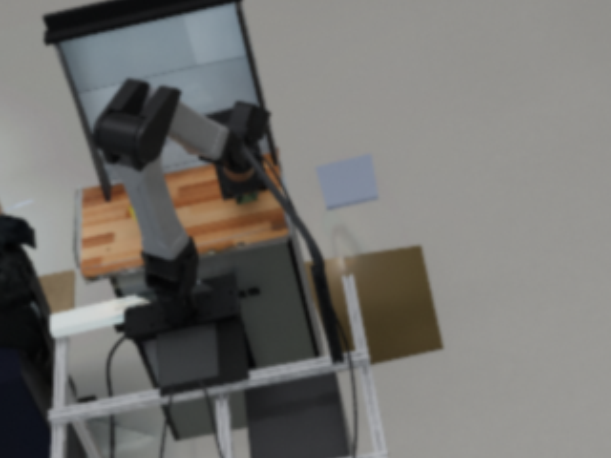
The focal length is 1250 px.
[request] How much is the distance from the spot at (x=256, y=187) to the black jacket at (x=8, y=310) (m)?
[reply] 0.51
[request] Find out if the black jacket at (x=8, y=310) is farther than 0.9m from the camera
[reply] yep
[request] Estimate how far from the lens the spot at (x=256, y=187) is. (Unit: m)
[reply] 2.26
